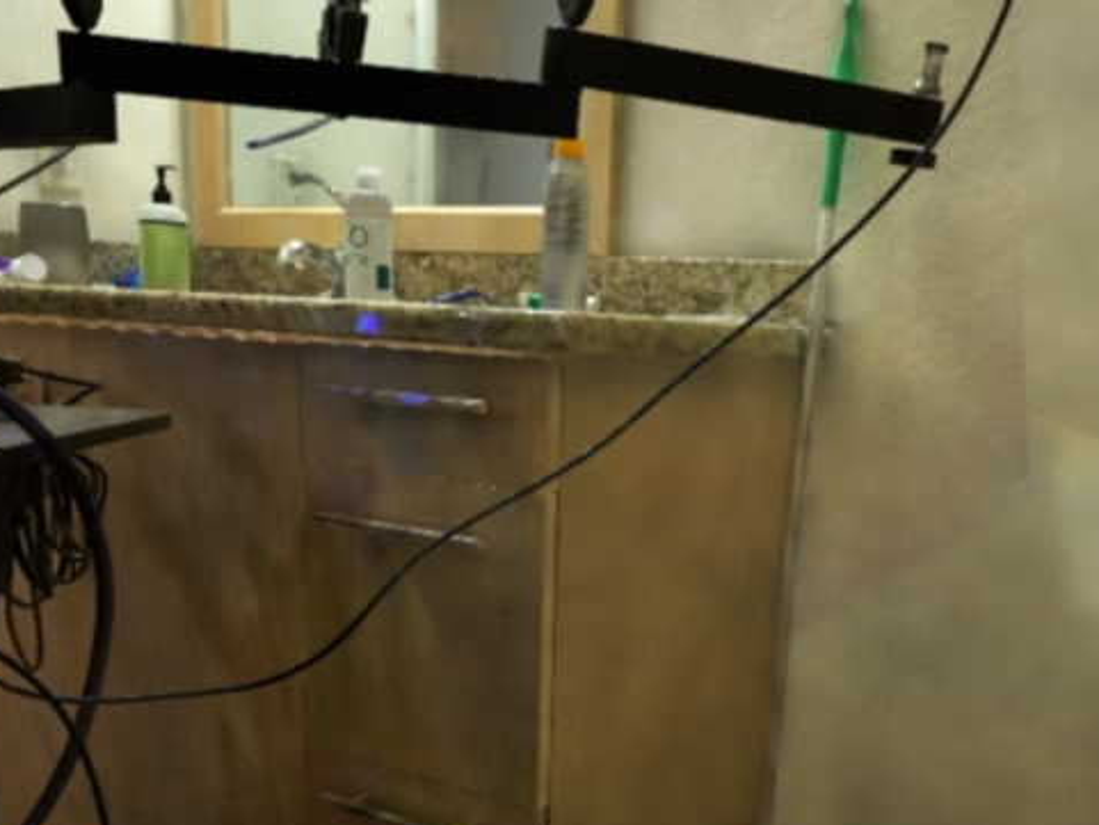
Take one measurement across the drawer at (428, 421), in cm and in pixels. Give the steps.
Actual span ≈ 11.6 cm
Endpoints: (425, 474), (434, 350)
Span in the image = sqrt((434 - 425)^2 + (474 - 350)^2) = 124 px
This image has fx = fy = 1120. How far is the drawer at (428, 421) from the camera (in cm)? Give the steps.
Distance from the camera = focal length * actual span / span in the image = 1120 * 11.6 / 124 = 104.8 cm
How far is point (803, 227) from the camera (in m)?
1.403
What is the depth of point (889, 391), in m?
1.380
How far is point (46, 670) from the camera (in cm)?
139.2
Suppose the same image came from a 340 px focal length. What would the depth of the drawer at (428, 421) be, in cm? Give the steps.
Distance from the camera = focal length * actual span / span in the image = 340 * 11.6 / 124 = 31.8 cm
